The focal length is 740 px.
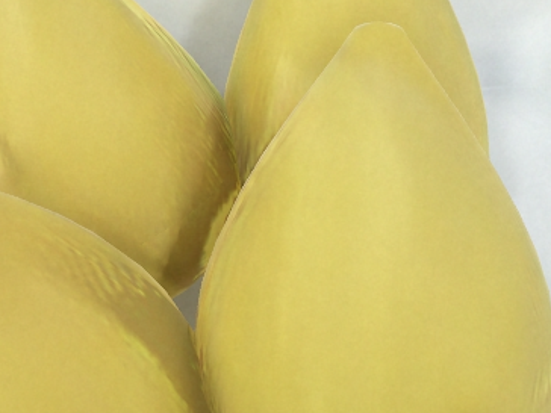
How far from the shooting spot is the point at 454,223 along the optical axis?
0.316 feet

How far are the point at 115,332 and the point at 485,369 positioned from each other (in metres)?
0.049

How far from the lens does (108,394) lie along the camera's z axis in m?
0.097

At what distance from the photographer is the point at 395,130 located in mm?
95

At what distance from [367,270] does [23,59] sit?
6.9 centimetres

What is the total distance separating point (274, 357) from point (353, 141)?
0.101 feet

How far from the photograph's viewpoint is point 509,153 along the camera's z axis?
0.670 ft

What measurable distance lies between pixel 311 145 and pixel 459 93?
2.10 inches

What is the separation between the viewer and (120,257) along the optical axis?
11.2 cm

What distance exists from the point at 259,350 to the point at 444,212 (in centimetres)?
3.1

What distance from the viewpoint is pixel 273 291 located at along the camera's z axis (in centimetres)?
10.1

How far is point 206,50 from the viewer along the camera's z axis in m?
0.198

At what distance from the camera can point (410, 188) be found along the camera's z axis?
0.310 feet

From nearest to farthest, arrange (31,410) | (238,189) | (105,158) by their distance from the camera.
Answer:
1. (31,410)
2. (105,158)
3. (238,189)

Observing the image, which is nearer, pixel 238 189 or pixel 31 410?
pixel 31 410

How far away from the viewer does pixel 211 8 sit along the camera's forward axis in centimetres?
18.9

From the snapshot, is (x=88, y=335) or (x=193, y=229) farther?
(x=193, y=229)

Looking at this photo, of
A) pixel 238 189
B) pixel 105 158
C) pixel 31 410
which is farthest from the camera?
pixel 238 189

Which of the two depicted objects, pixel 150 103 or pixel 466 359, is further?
pixel 150 103

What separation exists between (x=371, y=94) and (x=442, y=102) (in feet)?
0.035

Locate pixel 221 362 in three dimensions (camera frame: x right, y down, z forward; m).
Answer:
(-0.008, 0.023, 0.109)

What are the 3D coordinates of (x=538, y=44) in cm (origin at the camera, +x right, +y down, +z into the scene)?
(7.3, -4.5, 21.0)

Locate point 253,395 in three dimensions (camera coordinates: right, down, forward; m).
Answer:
(-0.003, 0.026, 0.105)
